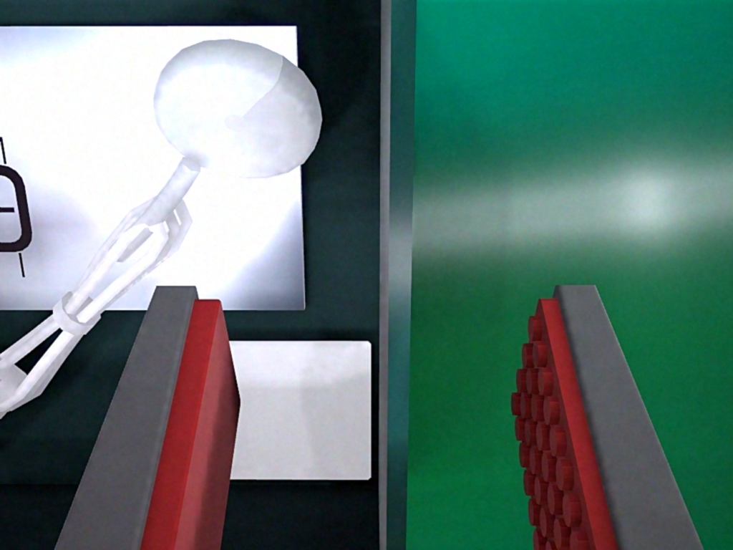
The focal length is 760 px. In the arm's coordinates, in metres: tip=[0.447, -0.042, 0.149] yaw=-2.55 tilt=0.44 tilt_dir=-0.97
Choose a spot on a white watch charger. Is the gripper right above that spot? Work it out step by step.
White watch charger: at (246, 126)
Where the gripper would land: (373, 238)
Offset right in the picture ≈ -0.021 m
Offset up in the picture ≈ 0.024 m
Picture right, in the arm's axes = (cos(yaw), sin(yaw)) = (cos(-2.55), sin(-2.55)) = (-0.830, -0.558)
Picture up, in the arm's axes = (-sin(yaw), cos(yaw)) = (0.558, -0.830)
Move = offset right · picture right + offset up · picture up = -0.021 · (-0.830, -0.558) + 0.024 · (0.558, -0.830) = (0.031, -0.008) m
Goal = tip + move = (0.447, -0.042) + (0.031, -0.008) = (0.478, -0.050) m
Length of the move = √(0.031² + (-0.008)²) = 0.032 m
Lined up (within 0.02 m)? 0.032 ≥ 0.02, so no
